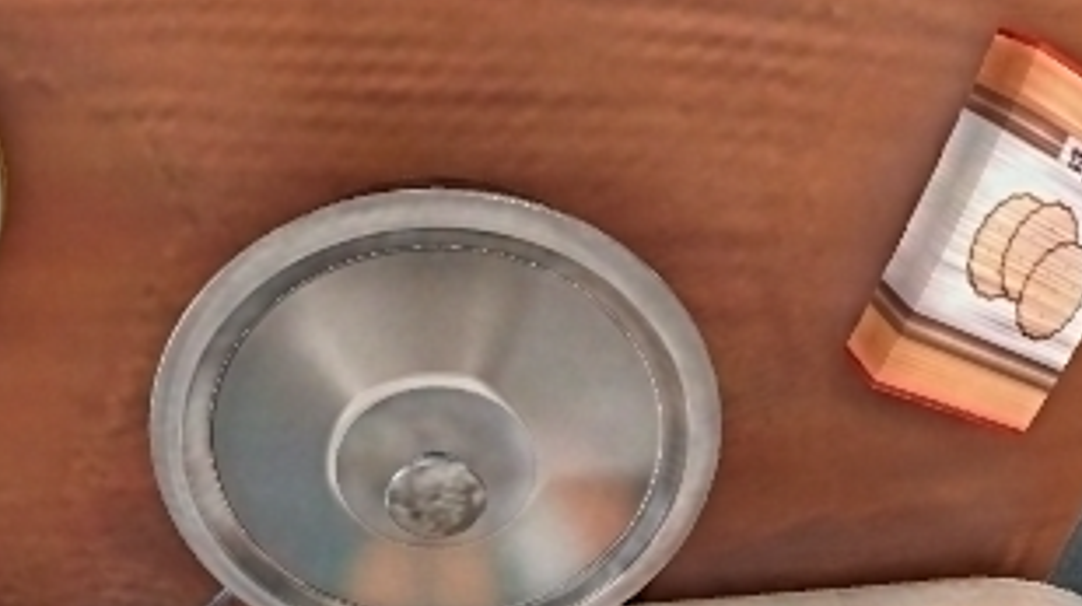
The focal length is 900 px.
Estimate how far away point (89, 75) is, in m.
0.149
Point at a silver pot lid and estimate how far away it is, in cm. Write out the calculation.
Position in the image: (449, 439)
Endpoints: (151, 425), (720, 425)
Size in pixels = 720 - 151 = 569 px
Real size ≈ 9.8 cm
Depth = focal length · real size / size in pixels = 900 · 9.8 / 569 = 15.5 cm
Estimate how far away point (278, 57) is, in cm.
14.9
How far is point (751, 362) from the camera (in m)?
0.180
